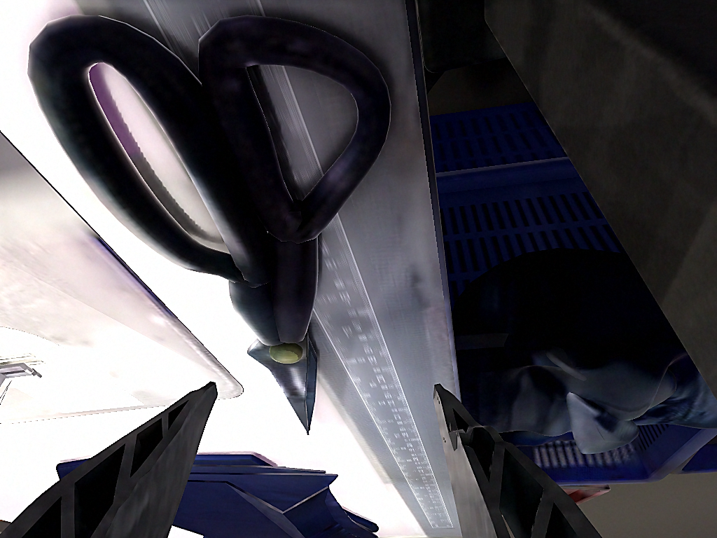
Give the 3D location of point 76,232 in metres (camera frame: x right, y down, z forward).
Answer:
(-0.098, -0.013, 0.143)

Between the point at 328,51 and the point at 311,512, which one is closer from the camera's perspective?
the point at 328,51

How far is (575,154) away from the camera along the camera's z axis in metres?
0.310

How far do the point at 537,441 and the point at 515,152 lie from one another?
1.579 ft

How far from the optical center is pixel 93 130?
104 mm

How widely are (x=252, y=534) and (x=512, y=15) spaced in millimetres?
632

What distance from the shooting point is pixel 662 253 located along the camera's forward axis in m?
0.215

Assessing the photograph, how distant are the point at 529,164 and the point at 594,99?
0.393 metres

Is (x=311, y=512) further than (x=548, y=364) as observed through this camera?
No

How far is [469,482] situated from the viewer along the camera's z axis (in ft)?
0.267

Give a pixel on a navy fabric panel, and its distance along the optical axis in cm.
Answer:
[237, 470], 30.9 cm

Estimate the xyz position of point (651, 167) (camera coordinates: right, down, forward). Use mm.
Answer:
(152, -53, 213)

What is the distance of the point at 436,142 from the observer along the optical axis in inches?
31.14

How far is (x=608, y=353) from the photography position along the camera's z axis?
1.445 ft

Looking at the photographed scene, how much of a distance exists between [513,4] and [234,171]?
0.421 meters

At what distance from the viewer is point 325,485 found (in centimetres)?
33.1

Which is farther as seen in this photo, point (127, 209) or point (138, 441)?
point (127, 209)

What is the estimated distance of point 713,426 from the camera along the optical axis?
0.564 metres
